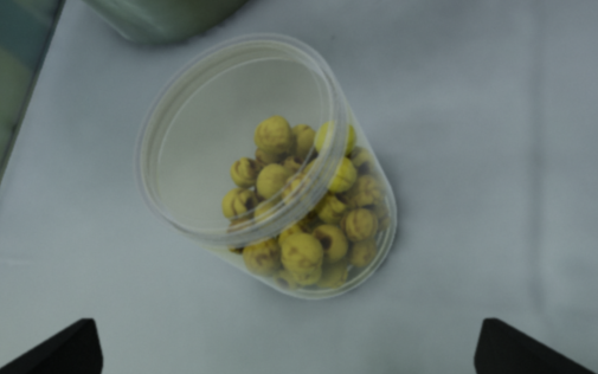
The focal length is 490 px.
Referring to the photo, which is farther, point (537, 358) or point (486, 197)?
point (486, 197)

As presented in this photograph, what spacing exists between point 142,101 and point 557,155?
31.5 cm

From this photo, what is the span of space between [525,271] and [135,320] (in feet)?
0.806

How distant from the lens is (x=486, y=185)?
0.921ft

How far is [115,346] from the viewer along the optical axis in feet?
1.074

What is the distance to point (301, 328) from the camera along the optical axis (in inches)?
11.24

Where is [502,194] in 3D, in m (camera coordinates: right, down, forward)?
(0.113, 0.004, 0.275)

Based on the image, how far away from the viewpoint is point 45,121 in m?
0.457

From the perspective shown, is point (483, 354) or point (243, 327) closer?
point (483, 354)

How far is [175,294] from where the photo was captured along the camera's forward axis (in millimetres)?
327

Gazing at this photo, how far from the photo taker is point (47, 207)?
0.408m

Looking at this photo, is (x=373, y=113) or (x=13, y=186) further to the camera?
(x=13, y=186)

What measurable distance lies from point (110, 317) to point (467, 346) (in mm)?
236

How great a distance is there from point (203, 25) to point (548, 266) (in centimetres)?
31.6

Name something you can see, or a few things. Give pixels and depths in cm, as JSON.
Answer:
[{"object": "clear plastic container", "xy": [252, 123], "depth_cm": 20.3}]

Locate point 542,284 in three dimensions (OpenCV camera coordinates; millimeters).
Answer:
(123, 49, 250)

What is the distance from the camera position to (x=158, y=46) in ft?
1.439

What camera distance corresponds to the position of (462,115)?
0.996ft
